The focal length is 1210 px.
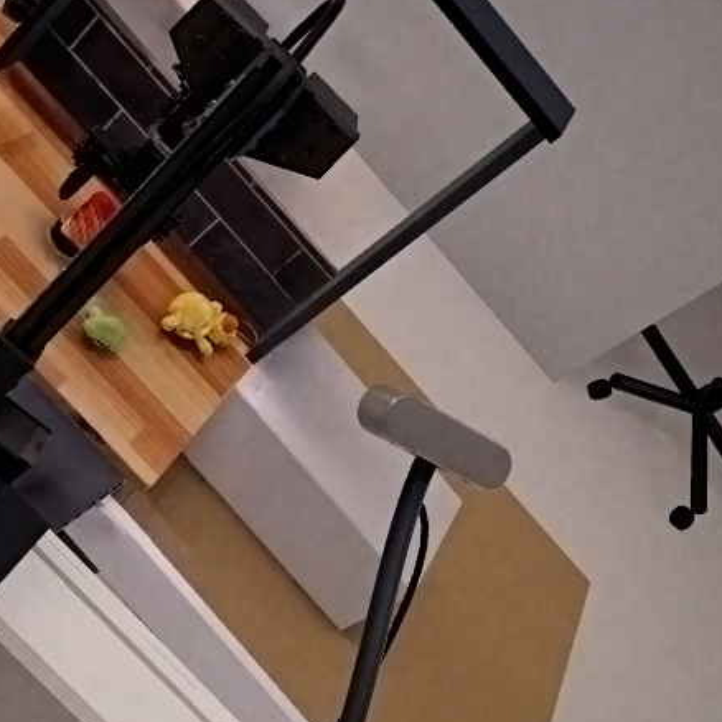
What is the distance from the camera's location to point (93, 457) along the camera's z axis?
965 mm

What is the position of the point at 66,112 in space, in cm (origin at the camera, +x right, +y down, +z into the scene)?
(-26.5, -22.3, 109.0)

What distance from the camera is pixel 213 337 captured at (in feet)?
3.470

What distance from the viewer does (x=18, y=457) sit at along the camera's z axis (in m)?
0.674

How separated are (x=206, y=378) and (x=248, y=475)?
0.134 m

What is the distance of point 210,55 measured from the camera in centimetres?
60.7

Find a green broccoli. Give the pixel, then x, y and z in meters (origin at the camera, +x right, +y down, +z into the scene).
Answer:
[103, 328], at (-0.204, -0.025, 0.950)

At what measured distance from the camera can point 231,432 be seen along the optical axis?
3.677 feet

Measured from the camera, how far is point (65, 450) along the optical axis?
38.25 inches

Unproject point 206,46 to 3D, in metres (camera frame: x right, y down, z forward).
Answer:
(-0.077, -0.156, 0.605)

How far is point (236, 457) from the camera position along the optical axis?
113.2 centimetres

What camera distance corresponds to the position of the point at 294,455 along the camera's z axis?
110.7 cm

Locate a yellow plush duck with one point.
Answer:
[183,320]

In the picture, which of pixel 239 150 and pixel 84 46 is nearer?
pixel 239 150

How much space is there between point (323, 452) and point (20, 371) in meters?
0.511

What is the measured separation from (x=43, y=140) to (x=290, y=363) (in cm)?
30.9

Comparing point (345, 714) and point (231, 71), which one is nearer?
point (345, 714)

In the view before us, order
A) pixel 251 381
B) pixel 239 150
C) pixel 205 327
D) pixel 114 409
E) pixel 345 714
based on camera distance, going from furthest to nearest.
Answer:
pixel 251 381 > pixel 205 327 > pixel 114 409 > pixel 239 150 > pixel 345 714

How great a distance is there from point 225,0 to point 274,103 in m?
0.056
